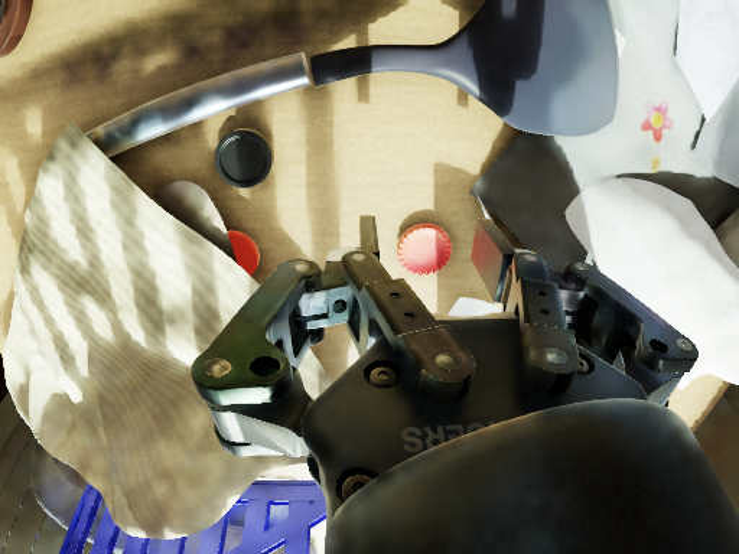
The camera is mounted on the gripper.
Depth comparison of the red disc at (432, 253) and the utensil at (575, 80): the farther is the red disc.
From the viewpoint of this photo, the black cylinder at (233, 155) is one hundred eighty-six millimetres away.
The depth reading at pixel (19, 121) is one hundred sixty-three millimetres.
